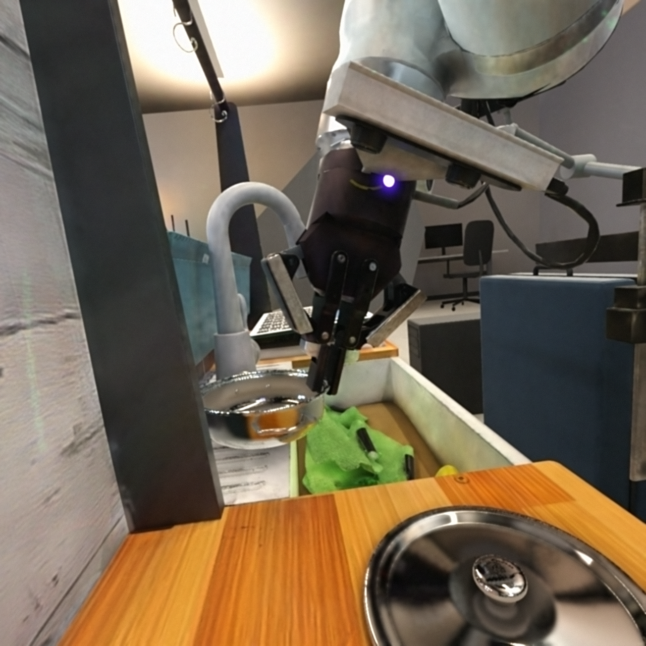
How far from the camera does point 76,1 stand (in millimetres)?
154

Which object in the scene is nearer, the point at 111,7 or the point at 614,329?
the point at 111,7

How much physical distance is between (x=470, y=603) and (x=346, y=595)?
46 mm

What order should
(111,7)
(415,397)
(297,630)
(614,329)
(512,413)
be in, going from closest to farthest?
(297,630) → (111,7) → (614,329) → (415,397) → (512,413)

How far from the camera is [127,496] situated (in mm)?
187

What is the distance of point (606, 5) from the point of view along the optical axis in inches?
7.66

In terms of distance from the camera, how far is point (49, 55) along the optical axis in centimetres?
15.6

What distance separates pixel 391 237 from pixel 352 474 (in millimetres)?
244

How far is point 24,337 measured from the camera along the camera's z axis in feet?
0.45

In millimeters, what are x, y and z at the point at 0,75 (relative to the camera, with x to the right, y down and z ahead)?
(-125, -96, 139)

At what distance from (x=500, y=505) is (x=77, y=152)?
0.27 m

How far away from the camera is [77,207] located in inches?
6.51

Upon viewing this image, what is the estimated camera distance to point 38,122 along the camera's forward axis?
157mm

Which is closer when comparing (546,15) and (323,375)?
(546,15)

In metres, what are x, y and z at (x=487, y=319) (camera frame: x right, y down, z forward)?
(0.564, -0.011, 1.228)

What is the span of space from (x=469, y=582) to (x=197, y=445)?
135mm

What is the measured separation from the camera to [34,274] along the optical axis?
0.476 feet
